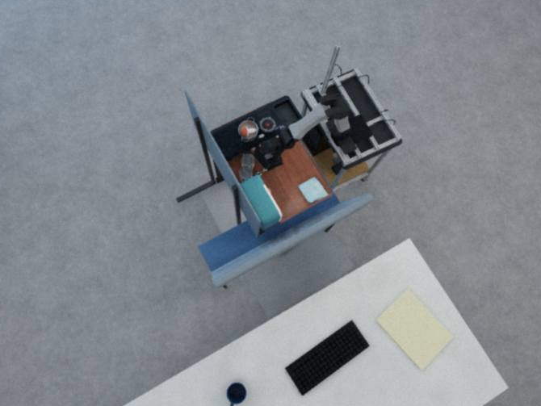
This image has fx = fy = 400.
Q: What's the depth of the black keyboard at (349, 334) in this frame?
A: I'd say 1.75m.
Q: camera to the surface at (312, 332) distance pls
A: Somewhere near 1.76m.
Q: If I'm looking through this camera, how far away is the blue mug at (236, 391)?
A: 1.67m, roughly.
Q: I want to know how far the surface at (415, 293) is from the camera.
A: I'd say 1.83m.
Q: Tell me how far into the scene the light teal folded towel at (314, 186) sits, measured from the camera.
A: It's roughly 1.97m from the lens.
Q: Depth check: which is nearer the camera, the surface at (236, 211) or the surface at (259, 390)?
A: The surface at (259, 390), by the look of it.
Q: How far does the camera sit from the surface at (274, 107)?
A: It's about 2.06m away.
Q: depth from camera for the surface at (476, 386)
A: That's 1.73m.
